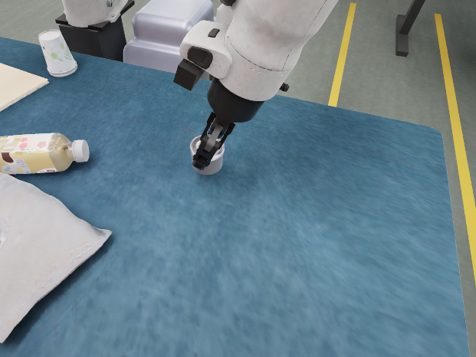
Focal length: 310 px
Depth comparison between the grey bag at (6, 258) and the paper cup at (49, 40): which is farther?
Answer: paper cup
I'm curious how wide the paper cup at (49, 40) is. Give it in centimeters.
Answer: 5.7
